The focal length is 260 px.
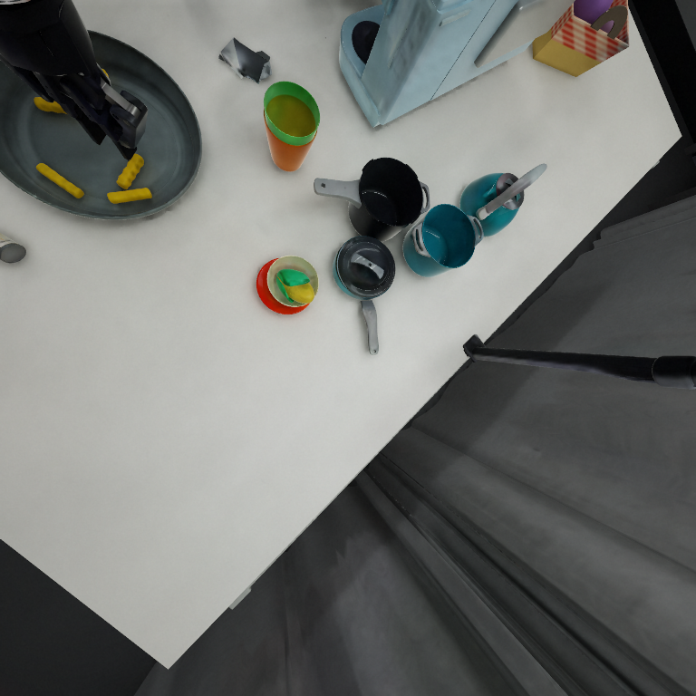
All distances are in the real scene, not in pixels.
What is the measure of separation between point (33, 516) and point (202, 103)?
64.7 cm

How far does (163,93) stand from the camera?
15.62 inches

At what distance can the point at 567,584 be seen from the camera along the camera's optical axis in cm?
46.4

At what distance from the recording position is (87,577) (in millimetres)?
367

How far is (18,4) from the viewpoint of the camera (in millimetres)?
186

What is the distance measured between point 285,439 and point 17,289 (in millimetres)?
417

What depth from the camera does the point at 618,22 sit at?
0.567 metres

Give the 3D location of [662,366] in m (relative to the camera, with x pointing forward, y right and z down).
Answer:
(0.311, 0.370, 0.022)

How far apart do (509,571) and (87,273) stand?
0.985 m

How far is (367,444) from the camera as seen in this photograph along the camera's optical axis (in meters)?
0.498

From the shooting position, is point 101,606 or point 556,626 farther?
point 556,626

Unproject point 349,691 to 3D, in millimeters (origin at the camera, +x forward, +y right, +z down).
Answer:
(578, 3, 750)

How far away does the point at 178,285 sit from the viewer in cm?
40.9

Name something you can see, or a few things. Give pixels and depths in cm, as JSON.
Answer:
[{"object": "black pot", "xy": [370, 198], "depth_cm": 50.8}, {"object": "teal pot", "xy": [434, 251], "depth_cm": 55.0}, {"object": "green cup", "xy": [300, 128], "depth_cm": 43.0}, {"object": "frying pan", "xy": [372, 312], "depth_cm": 48.2}, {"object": "cookware", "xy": [373, 260], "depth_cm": 48.1}]

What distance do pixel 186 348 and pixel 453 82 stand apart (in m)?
0.701

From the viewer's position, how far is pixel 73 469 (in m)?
0.365

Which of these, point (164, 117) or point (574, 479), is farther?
point (574, 479)
